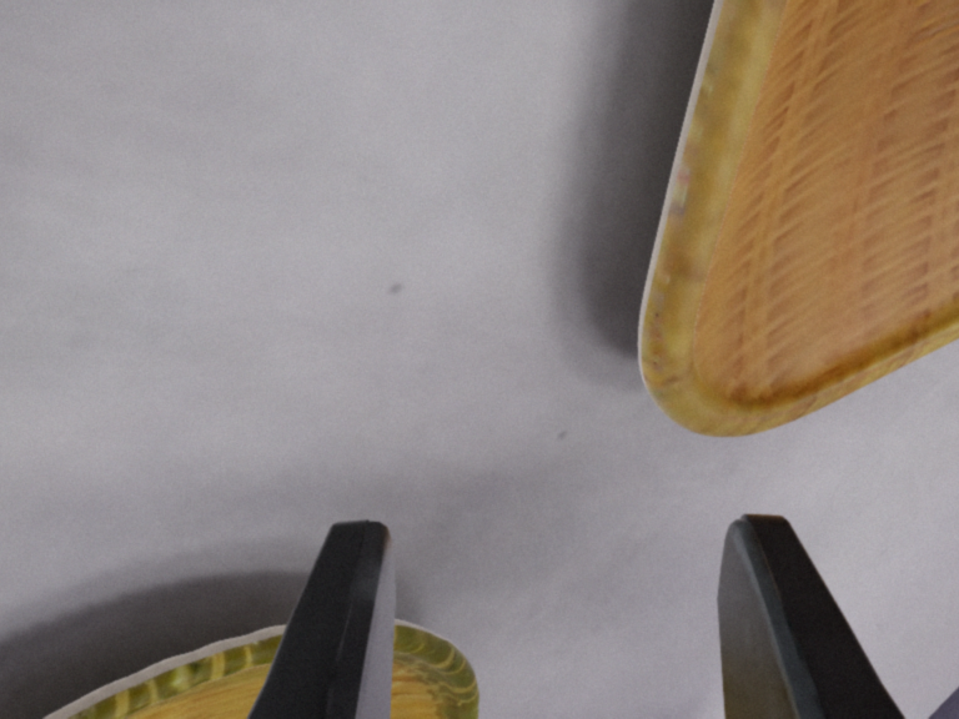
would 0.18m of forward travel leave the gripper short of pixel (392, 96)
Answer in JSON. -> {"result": false}
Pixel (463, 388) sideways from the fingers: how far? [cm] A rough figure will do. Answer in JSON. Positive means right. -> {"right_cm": -1}
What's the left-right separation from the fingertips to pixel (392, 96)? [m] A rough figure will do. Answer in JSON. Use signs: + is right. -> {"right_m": -0.02}
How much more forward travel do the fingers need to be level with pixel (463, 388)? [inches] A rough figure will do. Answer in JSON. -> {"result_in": 5}
